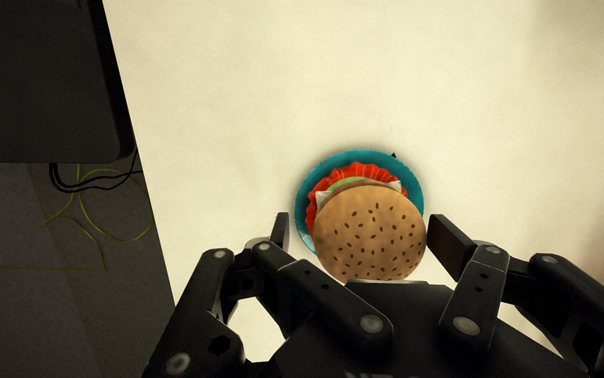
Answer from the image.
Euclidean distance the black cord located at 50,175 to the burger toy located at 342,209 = 10.8 in
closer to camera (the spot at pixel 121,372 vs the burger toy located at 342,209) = the burger toy located at 342,209
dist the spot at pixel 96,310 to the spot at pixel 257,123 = 64.7 in
